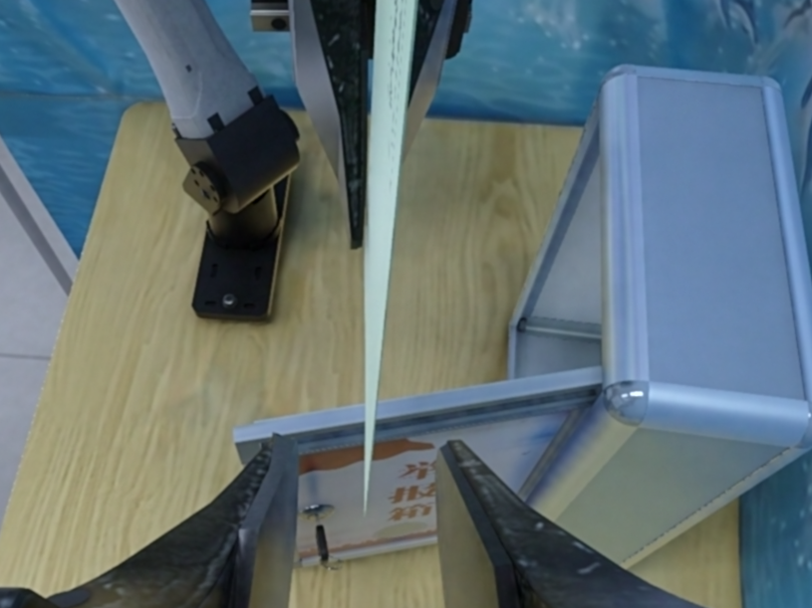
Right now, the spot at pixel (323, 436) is 20.3cm from the gripper tips.
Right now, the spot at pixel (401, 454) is 24.4cm from the gripper tips.
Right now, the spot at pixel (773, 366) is 26.0cm from the gripper tips.
